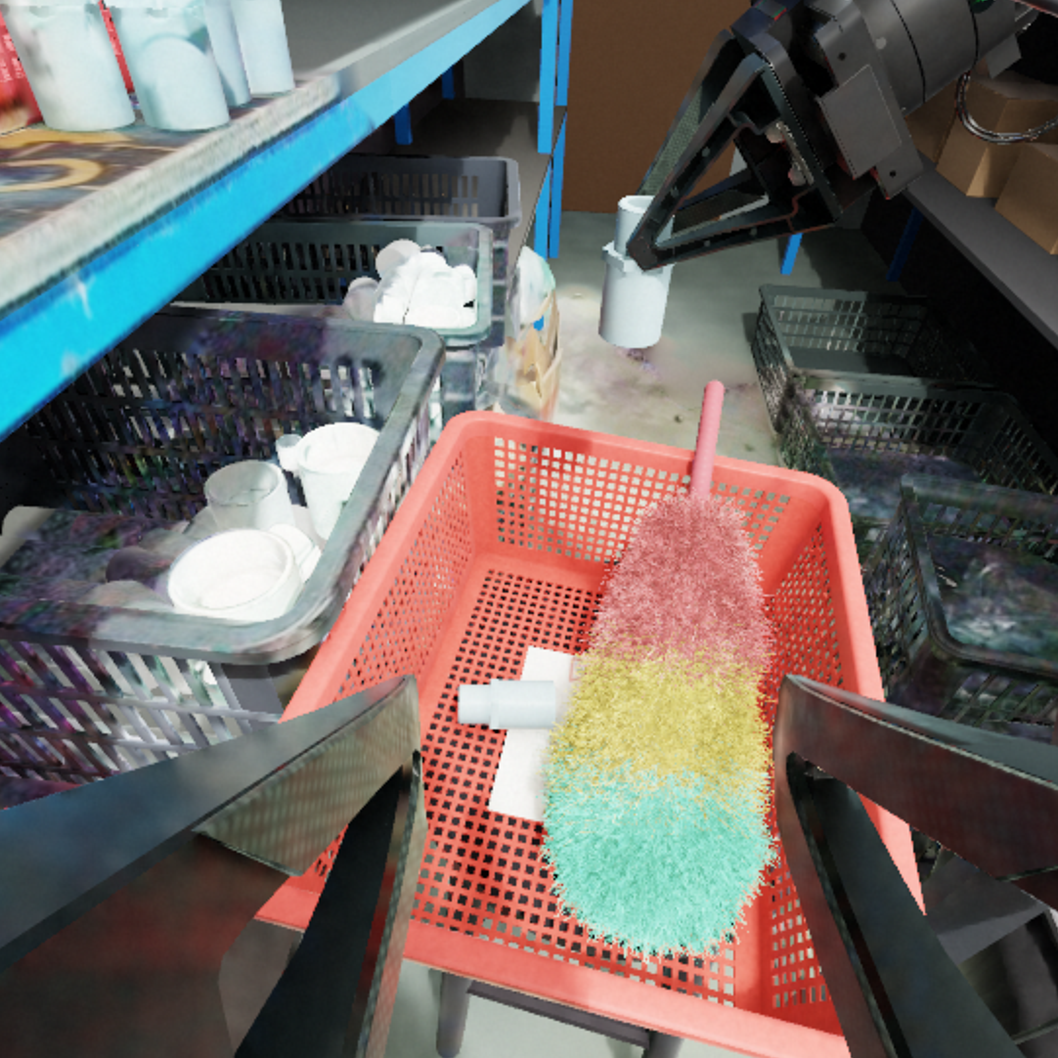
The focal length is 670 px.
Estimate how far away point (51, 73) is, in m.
0.251
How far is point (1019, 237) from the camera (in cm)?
142.0
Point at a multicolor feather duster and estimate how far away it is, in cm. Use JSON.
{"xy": [652, 853], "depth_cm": 31.5}
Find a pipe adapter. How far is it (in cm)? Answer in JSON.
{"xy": [186, 59], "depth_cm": 25.8}
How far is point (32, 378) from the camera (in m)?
0.193
